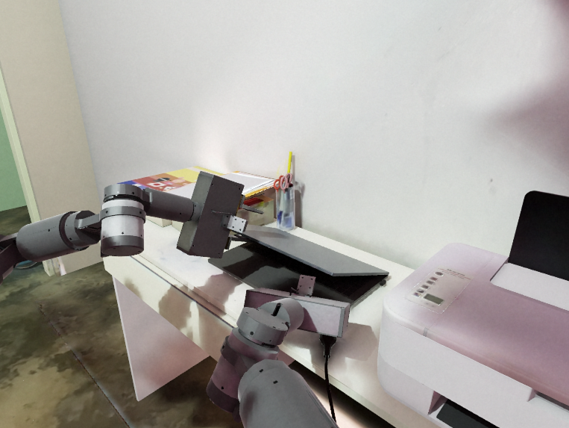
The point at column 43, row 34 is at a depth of 1.90 meters.
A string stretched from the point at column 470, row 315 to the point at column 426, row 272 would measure 0.11 meters.
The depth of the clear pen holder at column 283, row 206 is 1.07 meters.
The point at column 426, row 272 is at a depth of 0.60 meters.
